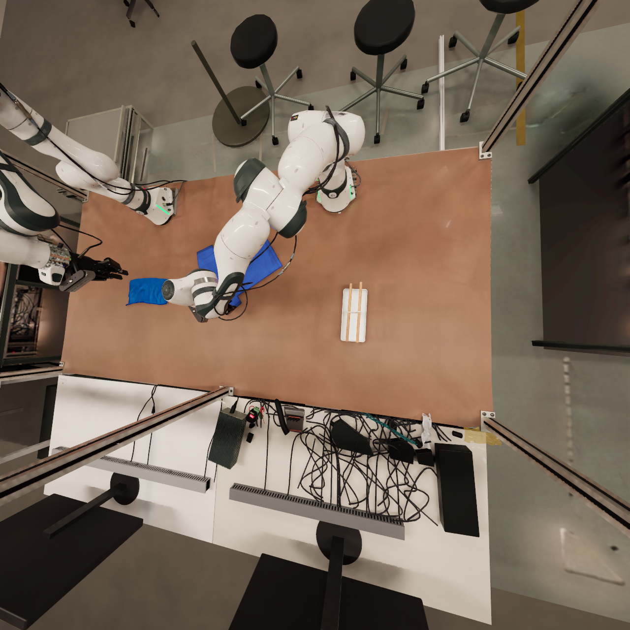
(1) So how far away from us is the blue towel at pixel [143, 290] in this picture? Reply in plain English.
Solution: The camera is 47.8in from the blue towel at pixel [143, 290].
(2) Depth to the point at [449, 274], please. Reply in plain English.
Solution: Looks like 34.5in.
(3) Would you say the point at [336, 353] sits under 90in away from the camera?
Solution: yes
(4) closer one? the point at [442, 361] / the point at [90, 496]
Reply in plain English.
Solution: Pretty sure it's the point at [442, 361].
(5) Measure the blue towel at pixel [143, 290] to the point at [336, 353], straight line. Reply in plain English.
Solution: Estimated: 47.1in.
(6) How much more remote from the camera is the point at [108, 329] than the point at [467, 482]? Reply in plain English.
Solution: Something like 19.0in.
